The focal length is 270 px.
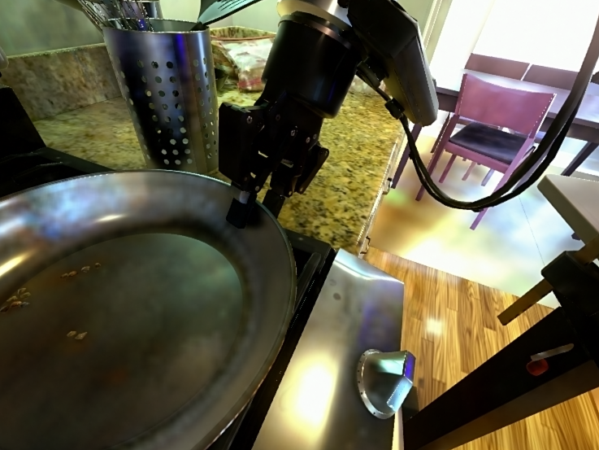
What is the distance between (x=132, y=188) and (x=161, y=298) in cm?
12.7

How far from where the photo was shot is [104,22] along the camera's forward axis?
1.099ft

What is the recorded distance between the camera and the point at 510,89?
4.793 feet

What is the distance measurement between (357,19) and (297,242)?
8.14 inches

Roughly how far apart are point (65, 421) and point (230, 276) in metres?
0.140

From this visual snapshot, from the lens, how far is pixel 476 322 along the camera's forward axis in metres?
1.318

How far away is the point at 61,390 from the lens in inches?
6.75

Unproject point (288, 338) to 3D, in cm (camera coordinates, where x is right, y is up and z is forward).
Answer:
(-1.0, -10.0, 23.1)

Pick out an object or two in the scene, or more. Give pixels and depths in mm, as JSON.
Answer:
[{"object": "stovetop", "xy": [69, 162], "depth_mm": 394}, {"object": "stove knob", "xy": [378, 376], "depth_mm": 205}, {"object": "dining chair", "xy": [506, 157], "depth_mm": 1626}, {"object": "grey utensil", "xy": [226, 7], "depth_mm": 337}]

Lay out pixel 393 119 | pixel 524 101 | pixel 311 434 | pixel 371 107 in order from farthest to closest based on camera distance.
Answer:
1. pixel 524 101
2. pixel 371 107
3. pixel 393 119
4. pixel 311 434

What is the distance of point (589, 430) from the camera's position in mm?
995

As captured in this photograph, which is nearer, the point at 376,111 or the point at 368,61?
the point at 368,61

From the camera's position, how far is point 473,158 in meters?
1.732

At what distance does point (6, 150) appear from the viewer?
1.314 ft

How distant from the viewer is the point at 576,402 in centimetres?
107.1

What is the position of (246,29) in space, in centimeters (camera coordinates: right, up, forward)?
(-17.6, 64.4, 94.2)

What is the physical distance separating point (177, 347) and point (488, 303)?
5.458 feet

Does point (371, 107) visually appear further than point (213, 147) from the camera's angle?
Yes
